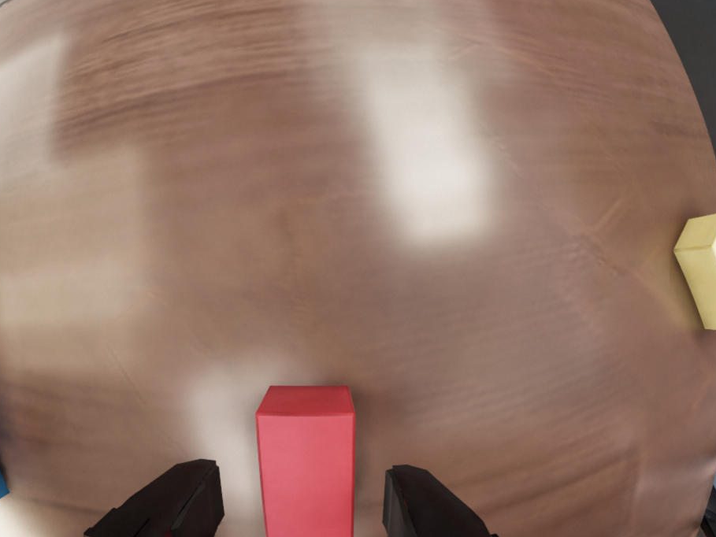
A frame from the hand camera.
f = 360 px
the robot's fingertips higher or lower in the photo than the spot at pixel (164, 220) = Lower
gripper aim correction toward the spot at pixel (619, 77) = Right 170 millimeters; up 175 millimeters
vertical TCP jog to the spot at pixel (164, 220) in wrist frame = Up 89 millimeters
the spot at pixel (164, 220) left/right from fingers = Left 55 millimeters
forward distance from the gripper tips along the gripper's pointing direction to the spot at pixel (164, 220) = 28 millimeters
